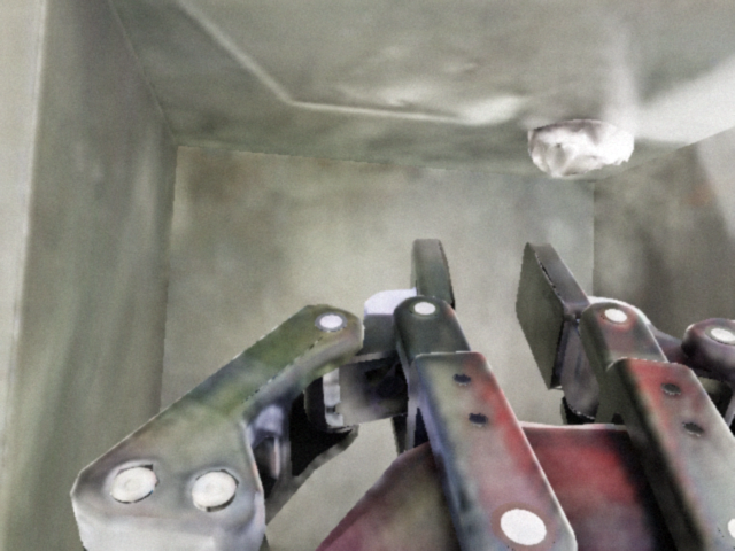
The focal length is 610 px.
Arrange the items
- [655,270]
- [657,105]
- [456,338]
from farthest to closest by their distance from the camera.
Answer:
[655,270] > [657,105] > [456,338]

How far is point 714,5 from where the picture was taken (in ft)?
0.53

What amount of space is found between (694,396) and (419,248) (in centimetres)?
7.7

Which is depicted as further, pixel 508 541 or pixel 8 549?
pixel 8 549

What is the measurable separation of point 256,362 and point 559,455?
49 mm

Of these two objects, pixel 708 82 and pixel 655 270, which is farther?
pixel 655 270

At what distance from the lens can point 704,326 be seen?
0.386 ft

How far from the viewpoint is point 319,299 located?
0.32 meters

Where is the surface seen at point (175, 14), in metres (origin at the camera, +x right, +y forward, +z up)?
(-0.056, 0.178, 0.076)

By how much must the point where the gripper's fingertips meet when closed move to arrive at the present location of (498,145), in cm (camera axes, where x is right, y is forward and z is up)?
(3.3, 12.6, 6.1)

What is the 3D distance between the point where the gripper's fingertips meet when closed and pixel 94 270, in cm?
10.6

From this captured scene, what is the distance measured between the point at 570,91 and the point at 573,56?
1.16 inches

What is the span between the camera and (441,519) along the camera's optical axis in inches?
3.01

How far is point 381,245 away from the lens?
33.2 centimetres

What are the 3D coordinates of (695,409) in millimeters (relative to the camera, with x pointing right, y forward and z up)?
(47, 87, -19)

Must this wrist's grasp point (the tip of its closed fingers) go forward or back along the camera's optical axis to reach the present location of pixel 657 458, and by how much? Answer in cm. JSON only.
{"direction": "back", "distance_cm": 8.7}

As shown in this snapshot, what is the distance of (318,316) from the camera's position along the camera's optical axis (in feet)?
0.38

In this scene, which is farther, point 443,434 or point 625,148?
point 625,148

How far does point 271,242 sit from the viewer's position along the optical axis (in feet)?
1.06

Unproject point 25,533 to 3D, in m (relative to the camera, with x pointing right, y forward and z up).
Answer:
(-0.071, 0.128, -0.054)

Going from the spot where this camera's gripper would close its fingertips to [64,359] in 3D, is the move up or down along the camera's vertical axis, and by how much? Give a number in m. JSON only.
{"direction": "down", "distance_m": 0.021}

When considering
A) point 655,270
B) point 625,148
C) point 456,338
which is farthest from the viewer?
point 655,270

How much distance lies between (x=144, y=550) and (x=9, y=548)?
0.213 ft

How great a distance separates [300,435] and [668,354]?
7.3cm

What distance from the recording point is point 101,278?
0.18 metres

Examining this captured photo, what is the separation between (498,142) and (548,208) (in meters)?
0.08

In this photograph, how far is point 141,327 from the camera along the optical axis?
0.24 meters
